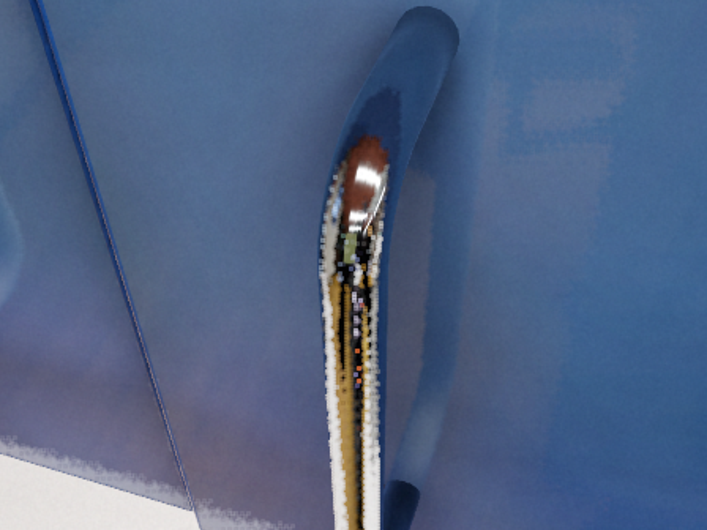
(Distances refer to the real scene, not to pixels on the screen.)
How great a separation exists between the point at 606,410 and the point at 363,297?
6.4 centimetres

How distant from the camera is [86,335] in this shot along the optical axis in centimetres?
17.9

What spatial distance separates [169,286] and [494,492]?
71 millimetres

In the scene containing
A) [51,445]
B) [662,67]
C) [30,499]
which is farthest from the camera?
[30,499]

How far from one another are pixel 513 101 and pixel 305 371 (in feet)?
0.230

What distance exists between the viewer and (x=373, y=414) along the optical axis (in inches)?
4.13

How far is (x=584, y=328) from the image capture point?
0.125 meters

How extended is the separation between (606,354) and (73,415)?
0.433 feet

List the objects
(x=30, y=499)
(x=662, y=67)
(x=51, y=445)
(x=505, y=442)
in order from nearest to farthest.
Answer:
(x=662, y=67) < (x=505, y=442) < (x=51, y=445) < (x=30, y=499)

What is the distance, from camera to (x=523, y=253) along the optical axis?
0.389 ft

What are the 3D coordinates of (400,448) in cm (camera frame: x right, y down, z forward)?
(0.9, 3.4, 16.3)

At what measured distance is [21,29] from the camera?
0.411 feet

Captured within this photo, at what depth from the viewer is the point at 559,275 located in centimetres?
11.9

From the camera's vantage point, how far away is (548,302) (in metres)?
0.123

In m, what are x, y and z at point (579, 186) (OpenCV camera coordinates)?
(0.027, -0.009, 0.108)

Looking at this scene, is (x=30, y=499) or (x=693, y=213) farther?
(x=30, y=499)

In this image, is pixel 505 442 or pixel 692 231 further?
pixel 505 442

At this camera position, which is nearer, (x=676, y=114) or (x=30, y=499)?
(x=676, y=114)

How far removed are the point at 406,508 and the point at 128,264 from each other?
0.070m

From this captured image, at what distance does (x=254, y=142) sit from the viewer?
120mm

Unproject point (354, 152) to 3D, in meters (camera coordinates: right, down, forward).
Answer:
(0.000, -0.011, 0.084)

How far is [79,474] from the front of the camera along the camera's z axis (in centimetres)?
23.1

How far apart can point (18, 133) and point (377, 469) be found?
0.254 ft
